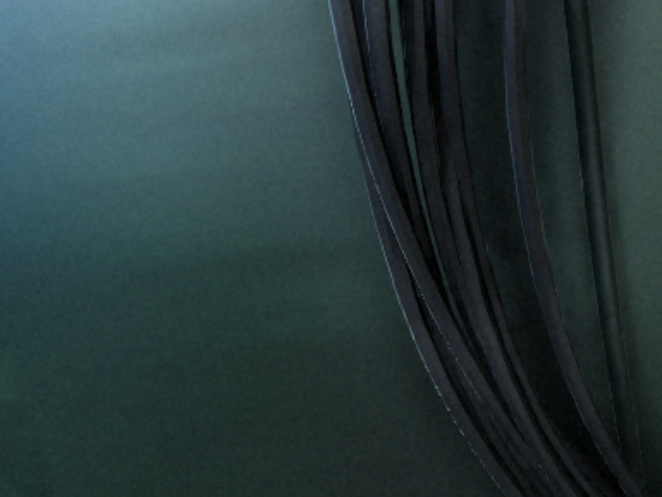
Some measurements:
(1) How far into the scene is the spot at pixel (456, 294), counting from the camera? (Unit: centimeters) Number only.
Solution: 19.8
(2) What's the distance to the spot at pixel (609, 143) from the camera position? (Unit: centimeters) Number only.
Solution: 20.6
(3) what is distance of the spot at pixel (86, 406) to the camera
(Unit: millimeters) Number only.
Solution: 240
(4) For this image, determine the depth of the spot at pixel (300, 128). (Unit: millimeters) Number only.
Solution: 207
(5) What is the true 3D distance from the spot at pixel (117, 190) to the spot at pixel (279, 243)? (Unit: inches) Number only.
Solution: 1.2
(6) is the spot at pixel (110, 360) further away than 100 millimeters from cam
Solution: Yes.
